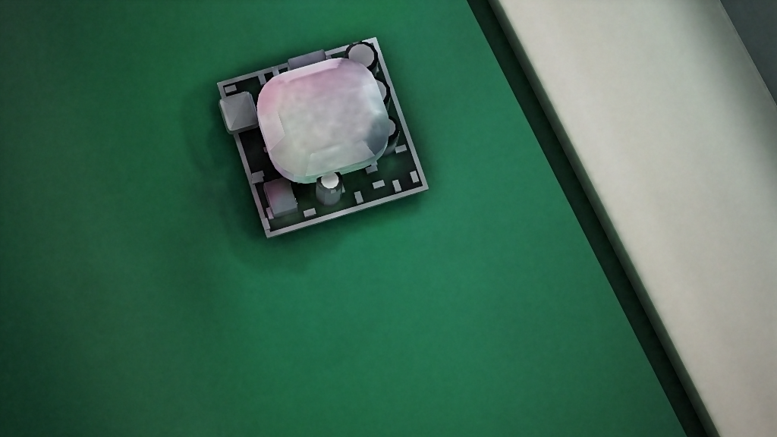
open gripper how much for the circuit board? ~4.0 centimetres
